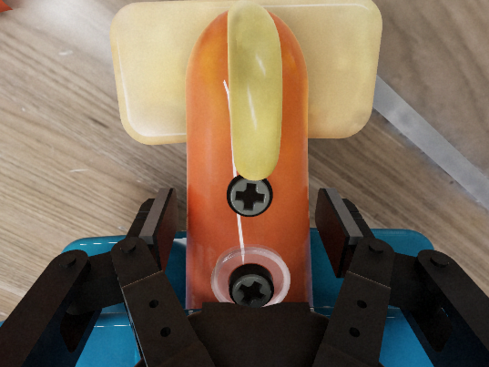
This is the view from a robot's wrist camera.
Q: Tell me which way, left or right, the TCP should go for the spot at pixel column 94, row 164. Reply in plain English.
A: The answer is left.
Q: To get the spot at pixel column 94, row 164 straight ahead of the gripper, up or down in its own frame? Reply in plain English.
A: The gripper should go down.
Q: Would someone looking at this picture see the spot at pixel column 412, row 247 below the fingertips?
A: Yes.
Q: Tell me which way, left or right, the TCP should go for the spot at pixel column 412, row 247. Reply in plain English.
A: The answer is right.
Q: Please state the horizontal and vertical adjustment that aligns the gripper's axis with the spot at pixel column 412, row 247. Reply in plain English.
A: Go 10.5 cm right and 4.5 cm down.
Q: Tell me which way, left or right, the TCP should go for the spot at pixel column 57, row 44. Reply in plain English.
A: The answer is left.
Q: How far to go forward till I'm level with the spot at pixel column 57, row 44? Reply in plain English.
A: Looks like 8.2 cm.
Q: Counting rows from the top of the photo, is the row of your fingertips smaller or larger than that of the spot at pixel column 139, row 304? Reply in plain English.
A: The row number is smaller for the fingertips.
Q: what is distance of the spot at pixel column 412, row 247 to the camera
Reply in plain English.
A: Close to 18.4 cm.
